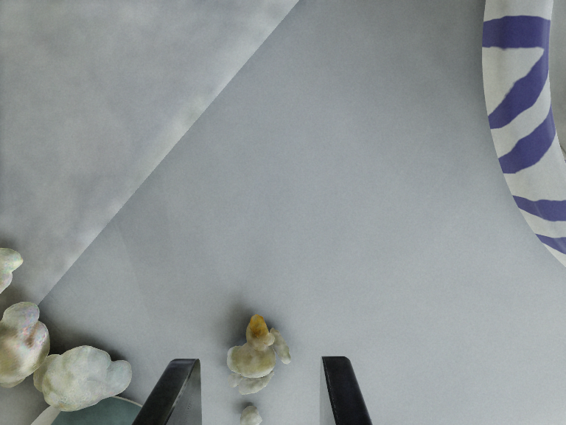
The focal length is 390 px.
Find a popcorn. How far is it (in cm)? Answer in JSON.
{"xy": [91, 367], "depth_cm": 12.7}
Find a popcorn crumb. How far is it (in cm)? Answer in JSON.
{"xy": [247, 419], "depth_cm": 14.3}
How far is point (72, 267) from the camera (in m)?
0.129
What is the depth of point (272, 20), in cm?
10.5
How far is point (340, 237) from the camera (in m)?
0.126
